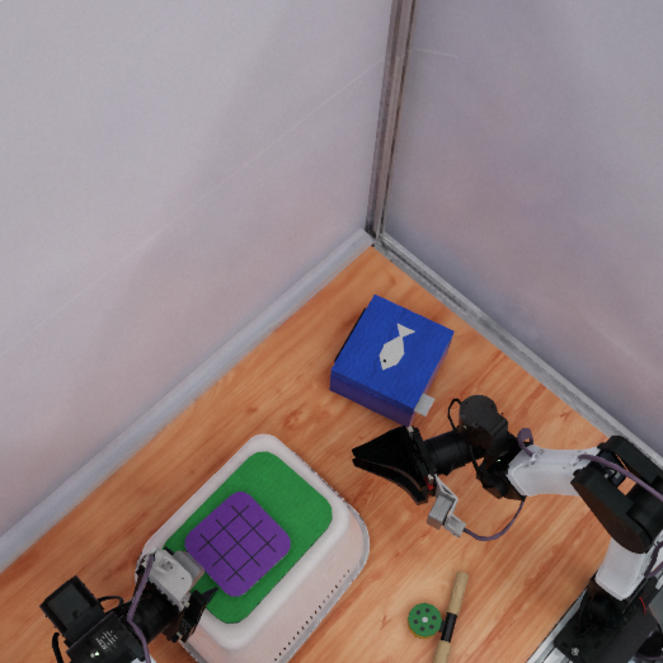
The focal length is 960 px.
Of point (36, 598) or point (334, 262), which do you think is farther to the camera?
point (334, 262)

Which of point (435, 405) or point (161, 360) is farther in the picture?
point (435, 405)

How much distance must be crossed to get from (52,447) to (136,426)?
0.627ft

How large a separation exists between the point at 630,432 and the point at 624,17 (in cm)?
83.0

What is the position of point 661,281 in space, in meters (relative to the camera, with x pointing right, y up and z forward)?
(0.486, 0.074, 1.410)

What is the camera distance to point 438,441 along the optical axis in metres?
1.45

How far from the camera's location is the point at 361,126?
1584mm

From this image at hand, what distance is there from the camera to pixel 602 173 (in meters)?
1.35

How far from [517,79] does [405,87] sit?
24.2 cm

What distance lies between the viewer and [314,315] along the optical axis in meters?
1.78

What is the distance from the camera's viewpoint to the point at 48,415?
4.663 feet

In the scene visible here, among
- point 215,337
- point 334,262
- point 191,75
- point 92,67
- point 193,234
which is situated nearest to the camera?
point 92,67

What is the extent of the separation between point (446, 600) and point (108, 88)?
95.2cm

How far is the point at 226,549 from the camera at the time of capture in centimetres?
138.2

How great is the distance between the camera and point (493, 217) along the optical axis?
1614mm

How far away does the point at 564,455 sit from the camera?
130.3 cm

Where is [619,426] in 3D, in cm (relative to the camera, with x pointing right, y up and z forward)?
(52.4, -17.2, 173.6)

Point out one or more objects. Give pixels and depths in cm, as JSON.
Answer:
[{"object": "green slab", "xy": [268, 475], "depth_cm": 143.7}, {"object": "purple square slab", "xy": [254, 544], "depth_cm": 138.6}, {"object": "rod", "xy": [422, 621], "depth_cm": 150.3}, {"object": "white laundry basket", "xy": [240, 658], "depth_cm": 137.5}, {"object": "tackle box", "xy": [382, 380], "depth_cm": 162.5}]
